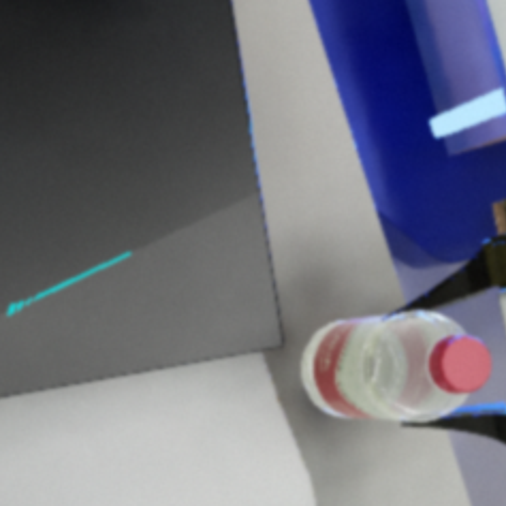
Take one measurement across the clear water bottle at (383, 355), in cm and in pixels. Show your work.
Real span ≈ 6.0 cm
Edges: (382, 316), (386, 418)
Apparent span = √((386 - 382)² + (418 - 316)²) = 102 px
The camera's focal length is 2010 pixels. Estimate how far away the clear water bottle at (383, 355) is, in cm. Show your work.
Depth = focal length · real span / apparent span = 2010 · 6.0 / 102 = 118.2 cm
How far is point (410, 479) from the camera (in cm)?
133.8
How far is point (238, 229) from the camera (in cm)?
123.7
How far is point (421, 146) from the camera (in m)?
2.030
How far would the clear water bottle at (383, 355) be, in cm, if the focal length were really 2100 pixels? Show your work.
Depth = focal length · real span / apparent span = 2100 · 6.0 / 102 = 123.5 cm
